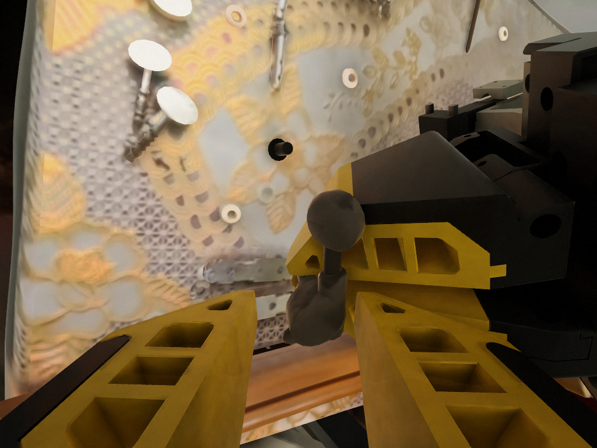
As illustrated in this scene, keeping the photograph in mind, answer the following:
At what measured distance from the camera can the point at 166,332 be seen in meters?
0.070

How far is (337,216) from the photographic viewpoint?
0.073m

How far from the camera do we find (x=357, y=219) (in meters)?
0.071

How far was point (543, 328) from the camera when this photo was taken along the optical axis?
0.076 meters

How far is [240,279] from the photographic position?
193mm

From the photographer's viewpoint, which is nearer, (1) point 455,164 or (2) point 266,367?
(1) point 455,164

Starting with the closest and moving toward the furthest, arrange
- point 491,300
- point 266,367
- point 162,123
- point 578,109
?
point 578,109, point 491,300, point 162,123, point 266,367

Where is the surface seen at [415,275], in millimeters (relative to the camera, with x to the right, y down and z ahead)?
(31, 14, 85)

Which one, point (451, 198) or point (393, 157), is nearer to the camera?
point (451, 198)

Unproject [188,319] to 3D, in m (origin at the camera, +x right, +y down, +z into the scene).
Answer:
(-0.025, 0.022, 0.072)

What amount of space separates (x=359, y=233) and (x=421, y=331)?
0.084 ft

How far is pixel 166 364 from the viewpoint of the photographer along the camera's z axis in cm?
6.0

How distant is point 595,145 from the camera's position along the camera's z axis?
6.2cm

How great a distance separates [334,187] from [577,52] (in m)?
0.064

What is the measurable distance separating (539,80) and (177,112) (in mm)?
150

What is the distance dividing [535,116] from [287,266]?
0.085 metres

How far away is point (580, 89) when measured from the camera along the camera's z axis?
65 mm
